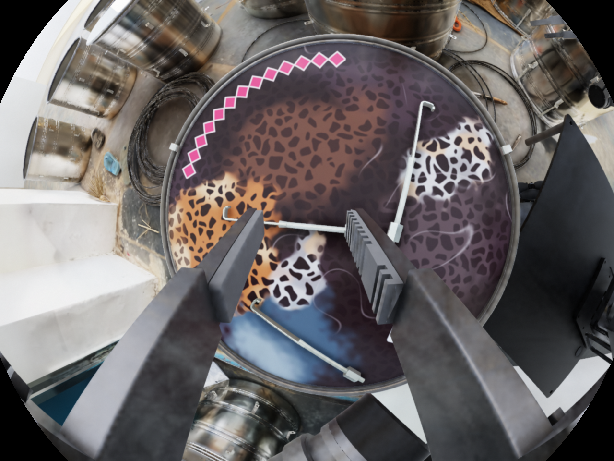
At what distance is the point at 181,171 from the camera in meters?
0.24

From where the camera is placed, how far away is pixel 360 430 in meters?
0.09

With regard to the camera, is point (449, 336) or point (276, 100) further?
point (276, 100)

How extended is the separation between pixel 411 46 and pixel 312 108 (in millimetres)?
485

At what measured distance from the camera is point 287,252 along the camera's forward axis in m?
0.22

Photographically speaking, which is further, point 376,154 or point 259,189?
point 259,189

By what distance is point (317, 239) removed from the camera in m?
0.21

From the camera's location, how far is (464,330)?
26 millimetres

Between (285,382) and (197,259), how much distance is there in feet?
0.59

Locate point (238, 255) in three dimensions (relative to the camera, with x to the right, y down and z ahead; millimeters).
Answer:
(-18, 6, 58)

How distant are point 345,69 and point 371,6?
0.34 metres

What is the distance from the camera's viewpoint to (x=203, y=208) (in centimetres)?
23.9

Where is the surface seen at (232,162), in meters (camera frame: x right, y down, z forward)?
(-0.079, -0.072, 0.228)

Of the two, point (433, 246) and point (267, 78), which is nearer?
point (433, 246)

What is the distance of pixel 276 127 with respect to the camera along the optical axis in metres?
0.21

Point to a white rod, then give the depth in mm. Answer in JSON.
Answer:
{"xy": [395, 233], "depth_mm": 188}

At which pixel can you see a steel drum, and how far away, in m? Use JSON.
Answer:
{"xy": [171, 27], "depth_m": 0.478}

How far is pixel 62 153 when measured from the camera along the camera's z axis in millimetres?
749

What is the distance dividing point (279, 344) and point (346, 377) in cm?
8.2
